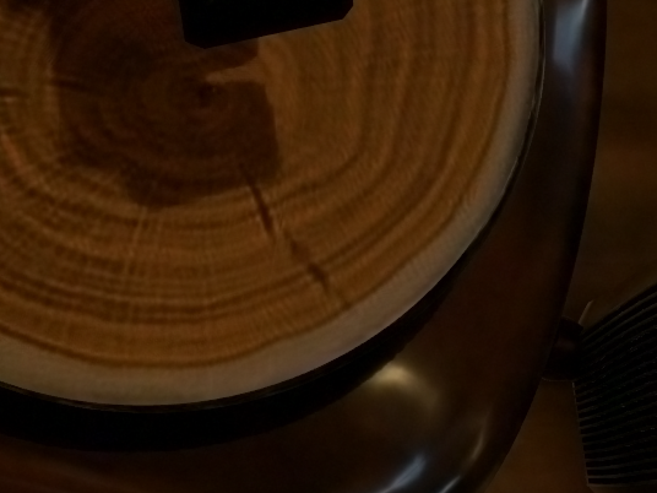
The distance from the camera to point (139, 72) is 639 millimeters.
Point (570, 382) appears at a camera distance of 1202 millimeters.
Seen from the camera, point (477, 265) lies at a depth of 731 millimeters.
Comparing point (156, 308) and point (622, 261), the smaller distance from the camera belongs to point (156, 308).
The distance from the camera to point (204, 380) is 620 millimeters.
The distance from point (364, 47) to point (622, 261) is 633 millimeters.
